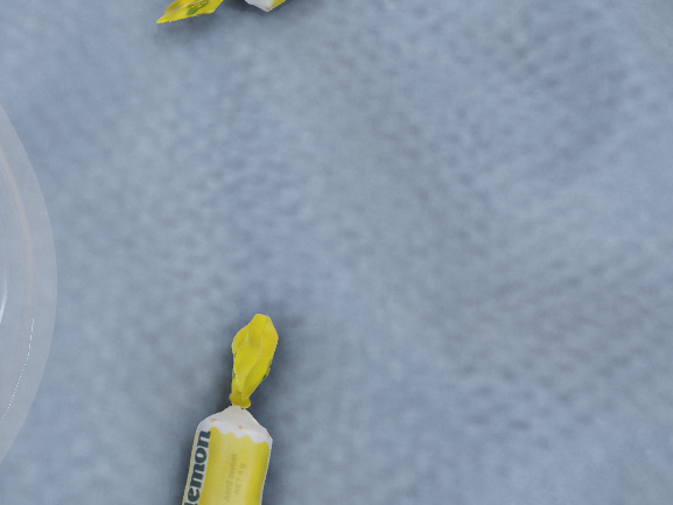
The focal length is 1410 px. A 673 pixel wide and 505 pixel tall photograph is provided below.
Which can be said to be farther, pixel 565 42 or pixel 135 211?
pixel 565 42

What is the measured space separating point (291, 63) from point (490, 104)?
0.131 feet

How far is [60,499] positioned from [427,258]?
8.0cm

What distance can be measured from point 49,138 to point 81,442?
0.190 feet

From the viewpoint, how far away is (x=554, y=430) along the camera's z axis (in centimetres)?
25.0

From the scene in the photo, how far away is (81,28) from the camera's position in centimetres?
26.6

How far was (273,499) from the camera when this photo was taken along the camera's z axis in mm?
242

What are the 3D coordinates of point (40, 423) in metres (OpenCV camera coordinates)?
(-0.051, 0.030, 0.241)

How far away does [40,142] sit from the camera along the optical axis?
0.258m

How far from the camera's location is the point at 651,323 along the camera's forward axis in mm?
266

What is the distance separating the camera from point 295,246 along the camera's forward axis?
0.846ft

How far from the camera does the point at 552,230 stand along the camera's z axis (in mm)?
272

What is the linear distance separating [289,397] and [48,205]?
0.184 feet

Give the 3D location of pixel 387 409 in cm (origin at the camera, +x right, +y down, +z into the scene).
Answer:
(0.9, 2.7, 24.9)

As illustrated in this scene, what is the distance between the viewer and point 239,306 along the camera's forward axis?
254mm

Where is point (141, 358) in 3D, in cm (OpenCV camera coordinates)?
(-3.4, 1.9, 24.8)

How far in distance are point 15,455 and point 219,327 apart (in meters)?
0.043

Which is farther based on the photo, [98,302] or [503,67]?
[503,67]

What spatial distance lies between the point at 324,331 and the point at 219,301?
0.020 meters

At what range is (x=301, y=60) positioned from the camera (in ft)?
0.896
